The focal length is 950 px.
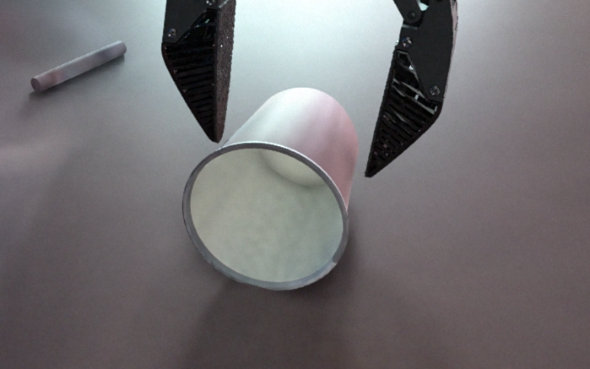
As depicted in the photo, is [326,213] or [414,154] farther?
[414,154]

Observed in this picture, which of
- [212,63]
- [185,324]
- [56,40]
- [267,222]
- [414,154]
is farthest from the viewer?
[56,40]

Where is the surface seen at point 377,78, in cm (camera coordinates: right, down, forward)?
(5.2, -6.7, 59.5)

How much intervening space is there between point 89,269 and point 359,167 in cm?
16.1

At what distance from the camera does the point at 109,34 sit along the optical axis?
0.606 meters

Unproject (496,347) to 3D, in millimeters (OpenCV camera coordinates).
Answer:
(88, 71, 407)

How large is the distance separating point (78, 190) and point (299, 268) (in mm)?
121

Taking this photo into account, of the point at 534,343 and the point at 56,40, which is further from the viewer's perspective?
the point at 56,40

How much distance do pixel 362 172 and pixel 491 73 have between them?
15.7cm

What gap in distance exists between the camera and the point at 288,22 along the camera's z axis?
64.7 cm

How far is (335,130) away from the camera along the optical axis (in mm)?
438

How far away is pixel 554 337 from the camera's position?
416mm

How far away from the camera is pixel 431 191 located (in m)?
0.499

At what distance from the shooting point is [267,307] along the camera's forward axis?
0.414 m

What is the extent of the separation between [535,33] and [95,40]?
1.005ft

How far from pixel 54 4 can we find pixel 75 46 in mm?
60

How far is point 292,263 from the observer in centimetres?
43.5

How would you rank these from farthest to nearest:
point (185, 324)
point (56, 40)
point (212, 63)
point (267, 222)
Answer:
1. point (56, 40)
2. point (267, 222)
3. point (212, 63)
4. point (185, 324)

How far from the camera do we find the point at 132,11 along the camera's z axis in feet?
2.086

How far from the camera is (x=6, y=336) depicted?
38.6cm

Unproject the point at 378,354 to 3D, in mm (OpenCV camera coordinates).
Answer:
(35, 72, 397)

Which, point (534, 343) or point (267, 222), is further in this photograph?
point (267, 222)

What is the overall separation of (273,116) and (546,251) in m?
0.154
